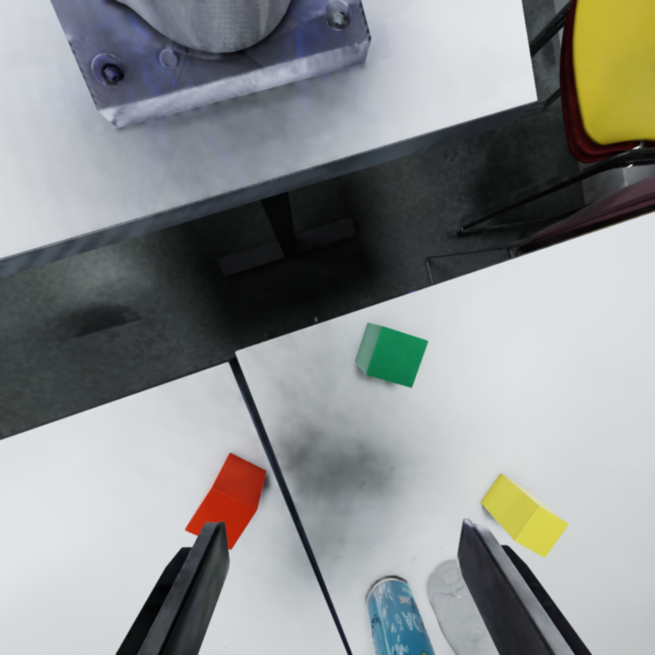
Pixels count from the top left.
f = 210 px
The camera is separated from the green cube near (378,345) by 7.9 in.
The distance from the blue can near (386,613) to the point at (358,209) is 44.0 in.
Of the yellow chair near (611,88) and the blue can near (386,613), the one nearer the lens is the blue can.
